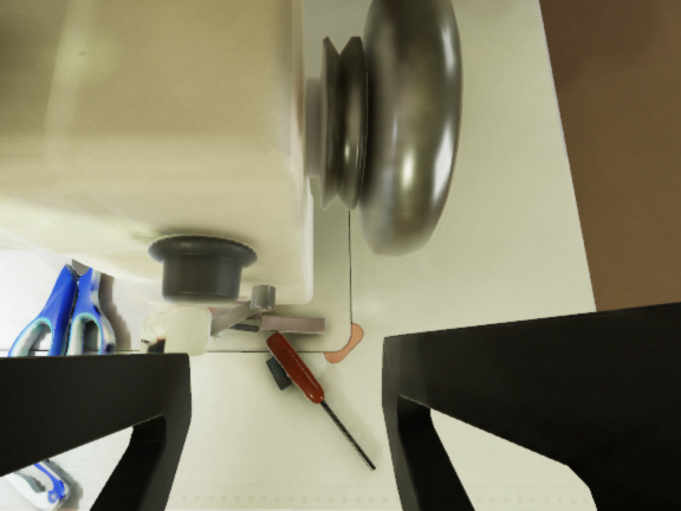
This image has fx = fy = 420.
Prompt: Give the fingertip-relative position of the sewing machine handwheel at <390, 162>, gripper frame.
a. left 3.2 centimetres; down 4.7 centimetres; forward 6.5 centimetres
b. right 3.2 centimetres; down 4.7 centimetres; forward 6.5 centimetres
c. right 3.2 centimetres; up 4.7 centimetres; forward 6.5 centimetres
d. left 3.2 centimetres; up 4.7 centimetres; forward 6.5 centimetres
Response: c

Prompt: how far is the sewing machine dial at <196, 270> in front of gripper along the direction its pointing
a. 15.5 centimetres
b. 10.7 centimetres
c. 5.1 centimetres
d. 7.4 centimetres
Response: b

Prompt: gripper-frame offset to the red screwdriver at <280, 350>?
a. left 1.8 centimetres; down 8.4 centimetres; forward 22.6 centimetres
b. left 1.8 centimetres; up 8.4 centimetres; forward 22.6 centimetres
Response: a

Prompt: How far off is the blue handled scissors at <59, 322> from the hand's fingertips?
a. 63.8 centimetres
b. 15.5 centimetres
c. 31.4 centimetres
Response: c

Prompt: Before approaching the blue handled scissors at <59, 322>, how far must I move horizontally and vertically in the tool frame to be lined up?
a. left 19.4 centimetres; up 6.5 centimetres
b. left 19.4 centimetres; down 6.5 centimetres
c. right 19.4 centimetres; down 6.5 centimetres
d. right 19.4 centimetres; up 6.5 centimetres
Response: b

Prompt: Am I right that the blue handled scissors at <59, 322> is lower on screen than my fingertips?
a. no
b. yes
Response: a

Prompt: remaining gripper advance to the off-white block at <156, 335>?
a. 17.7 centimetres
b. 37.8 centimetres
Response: a

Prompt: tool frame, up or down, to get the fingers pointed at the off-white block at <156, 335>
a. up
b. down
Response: b

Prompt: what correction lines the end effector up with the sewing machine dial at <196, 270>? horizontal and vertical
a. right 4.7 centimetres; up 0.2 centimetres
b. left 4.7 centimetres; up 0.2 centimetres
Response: b

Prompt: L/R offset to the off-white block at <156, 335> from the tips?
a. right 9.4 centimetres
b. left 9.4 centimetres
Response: b

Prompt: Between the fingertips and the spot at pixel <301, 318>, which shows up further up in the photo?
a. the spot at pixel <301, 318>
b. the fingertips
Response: a

